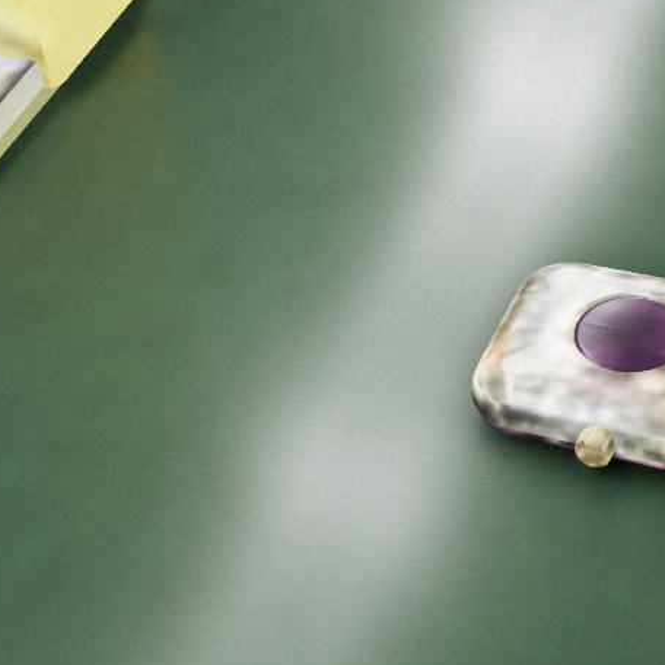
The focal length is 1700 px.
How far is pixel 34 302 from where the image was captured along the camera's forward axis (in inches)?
12.24

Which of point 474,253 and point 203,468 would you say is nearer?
point 203,468

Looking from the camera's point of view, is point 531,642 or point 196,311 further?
point 196,311

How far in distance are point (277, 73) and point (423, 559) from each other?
13.9 centimetres

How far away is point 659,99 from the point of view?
1.095 feet

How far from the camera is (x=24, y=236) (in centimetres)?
32.6

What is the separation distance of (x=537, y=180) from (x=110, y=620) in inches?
4.77

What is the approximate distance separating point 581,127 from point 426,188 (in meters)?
0.03

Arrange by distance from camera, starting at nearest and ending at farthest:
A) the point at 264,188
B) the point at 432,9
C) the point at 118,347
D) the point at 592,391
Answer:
the point at 592,391 → the point at 118,347 → the point at 264,188 → the point at 432,9

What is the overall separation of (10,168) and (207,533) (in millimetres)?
113

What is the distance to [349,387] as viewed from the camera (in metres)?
0.28

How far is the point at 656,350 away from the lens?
0.26m

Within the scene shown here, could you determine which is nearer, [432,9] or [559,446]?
[559,446]

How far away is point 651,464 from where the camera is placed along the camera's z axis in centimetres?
25.8

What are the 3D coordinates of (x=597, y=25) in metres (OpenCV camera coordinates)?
(0.056, -0.064, 0.357)

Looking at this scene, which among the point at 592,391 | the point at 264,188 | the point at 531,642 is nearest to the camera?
the point at 531,642

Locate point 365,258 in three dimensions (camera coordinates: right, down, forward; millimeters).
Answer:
(6, -13, 308)

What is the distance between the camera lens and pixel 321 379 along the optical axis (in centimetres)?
28.6

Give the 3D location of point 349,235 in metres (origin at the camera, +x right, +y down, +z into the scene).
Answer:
(0.003, -0.018, 0.314)

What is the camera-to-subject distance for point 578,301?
277 millimetres

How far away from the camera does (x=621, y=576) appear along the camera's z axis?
24.6cm

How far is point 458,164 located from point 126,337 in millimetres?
74

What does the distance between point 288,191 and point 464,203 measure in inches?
1.36
